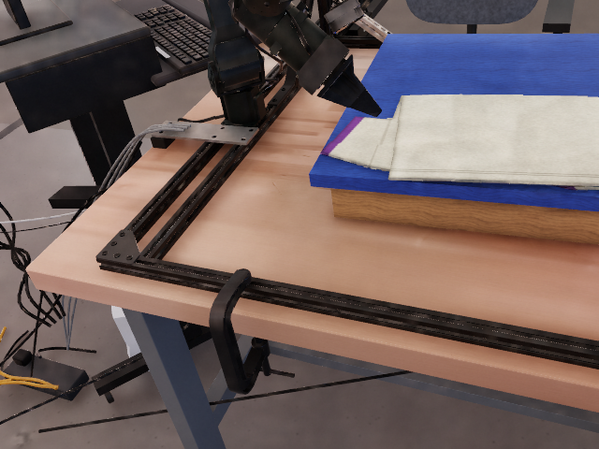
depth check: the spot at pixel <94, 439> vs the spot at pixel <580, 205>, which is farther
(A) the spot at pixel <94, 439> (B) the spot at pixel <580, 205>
A
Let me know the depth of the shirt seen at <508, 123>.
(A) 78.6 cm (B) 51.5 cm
A
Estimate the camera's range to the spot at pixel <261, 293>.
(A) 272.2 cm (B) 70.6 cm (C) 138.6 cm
B
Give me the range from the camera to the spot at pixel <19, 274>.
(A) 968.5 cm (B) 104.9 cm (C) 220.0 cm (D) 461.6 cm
C
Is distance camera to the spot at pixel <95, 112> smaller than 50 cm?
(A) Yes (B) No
B
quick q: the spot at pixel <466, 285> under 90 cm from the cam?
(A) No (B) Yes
B
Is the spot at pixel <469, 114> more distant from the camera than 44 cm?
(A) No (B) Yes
B
